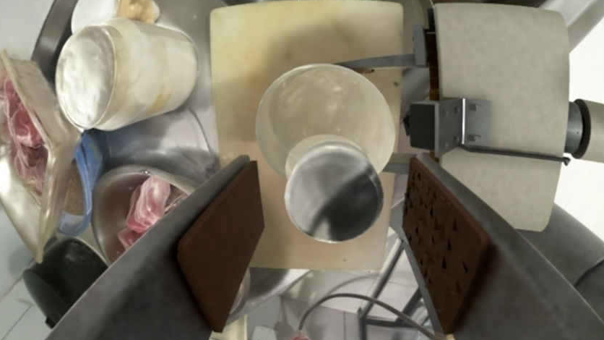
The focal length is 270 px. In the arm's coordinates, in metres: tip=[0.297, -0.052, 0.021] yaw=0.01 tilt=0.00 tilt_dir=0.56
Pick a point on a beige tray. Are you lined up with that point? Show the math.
Beige tray: at (66, 143)
Where the gripper would land: (332, 134)
Offset right in the picture: about -0.286 m
Offset up in the picture: about 0.014 m, ignoring height (the point only appears below the landing spot because of the viewpoint)
Picture right, in the arm's axes = (cos(yaw), sin(yaw)) = (cos(0.01), sin(0.01)) = (1.000, 0.010)
Picture up, in the arm's axes = (-sin(yaw), cos(yaw)) = (-0.010, 1.000)
Move = offset right * picture right + offset up * picture up = -0.286 * (1.000, 0.010) + 0.014 * (-0.010, 1.000) = (-0.286, 0.011) m
New position = tip + move = (0.297, -0.052) + (-0.286, 0.011) = (0.011, -0.041) m
Length of the move = sqrt((-0.286)^2 + 0.011^2) = 0.286 m
Lined up (within 0.02 m)? 0.286 >= 0.02, so no
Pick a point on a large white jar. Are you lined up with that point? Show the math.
Large white jar: at (167, 70)
Where the gripper would land: (332, 134)
Offset right in the picture: about -0.166 m
Offset up in the picture: about 0.064 m
Picture right, in the arm's axes = (cos(yaw), sin(yaw)) = (cos(0.01), sin(0.01)) = (1.000, 0.010)
Picture up, in the arm's axes = (-sin(yaw), cos(yaw)) = (-0.010, 1.000)
Move = offset right * picture right + offset up * picture up = -0.166 * (1.000, 0.010) + 0.064 * (-0.010, 1.000) = (-0.167, 0.062) m
New position = tip + move = (0.297, -0.052) + (-0.167, 0.062) = (0.130, 0.010) m
Length of the move = sqrt((-0.167)^2 + 0.062^2) = 0.178 m
Lined up (within 0.02 m)? 0.178 >= 0.02, so no
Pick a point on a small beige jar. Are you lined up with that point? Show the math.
Small beige jar: at (144, 10)
Where the gripper would land: (332, 134)
Offset right in the picture: about -0.238 m
Offset up in the picture: about 0.161 m
Picture right, in the arm's axes = (cos(yaw), sin(yaw)) = (cos(0.01), sin(0.01)) = (1.000, 0.010)
Picture up, in the arm's axes = (-sin(yaw), cos(yaw)) = (-0.010, 1.000)
Move = offset right * picture right + offset up * picture up = -0.238 * (1.000, 0.010) + 0.161 * (-0.010, 1.000) = (-0.240, 0.159) m
New position = tip + move = (0.297, -0.052) + (-0.240, 0.159) = (0.057, 0.107) m
Length of the move = sqrt((-0.240)^2 + 0.159^2) = 0.288 m
Lined up (within 0.02 m)? 0.288 >= 0.02, so no
